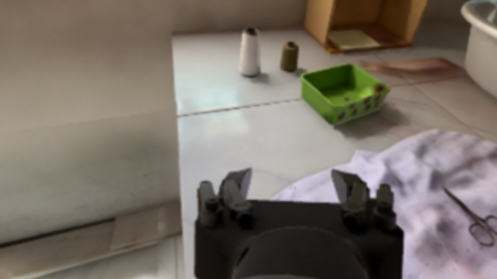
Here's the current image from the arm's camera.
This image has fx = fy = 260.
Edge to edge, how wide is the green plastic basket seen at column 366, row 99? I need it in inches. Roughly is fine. Roughly 6 inches.
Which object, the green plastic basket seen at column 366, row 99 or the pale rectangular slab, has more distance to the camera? The pale rectangular slab.
